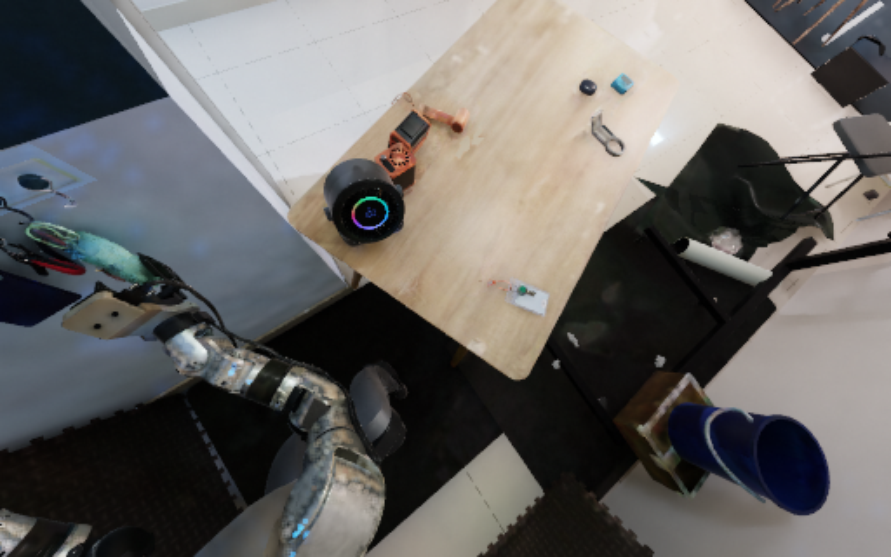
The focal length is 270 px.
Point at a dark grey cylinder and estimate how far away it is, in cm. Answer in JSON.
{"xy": [354, 199], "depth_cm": 49.8}
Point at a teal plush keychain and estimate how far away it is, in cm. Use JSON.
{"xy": [131, 272], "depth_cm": 39.0}
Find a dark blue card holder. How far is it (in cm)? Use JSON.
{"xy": [44, 300], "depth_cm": 38.8}
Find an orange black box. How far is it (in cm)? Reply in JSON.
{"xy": [416, 131], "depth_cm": 64.4}
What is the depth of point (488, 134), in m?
0.777
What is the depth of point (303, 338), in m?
1.270
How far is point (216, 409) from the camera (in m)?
1.153
